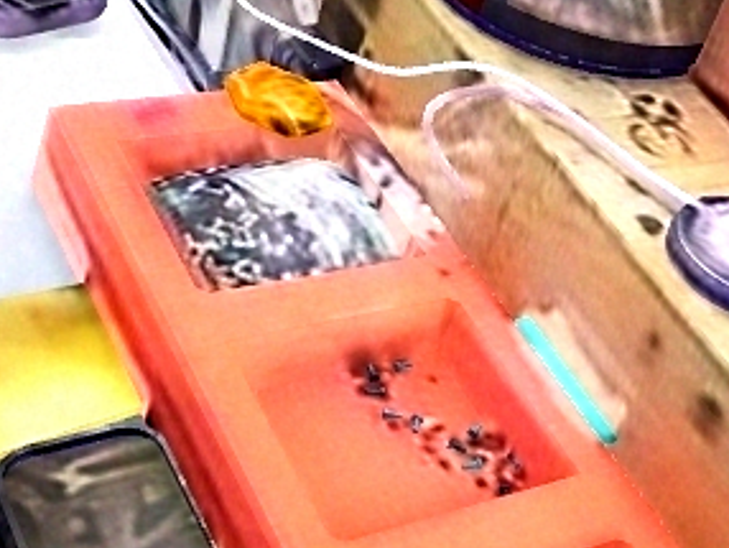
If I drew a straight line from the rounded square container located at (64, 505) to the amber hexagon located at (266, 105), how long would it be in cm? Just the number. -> 12.5
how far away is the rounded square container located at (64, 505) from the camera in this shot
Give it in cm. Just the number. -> 30.4
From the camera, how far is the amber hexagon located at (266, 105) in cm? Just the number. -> 37.9
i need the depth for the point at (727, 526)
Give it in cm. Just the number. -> 29.2
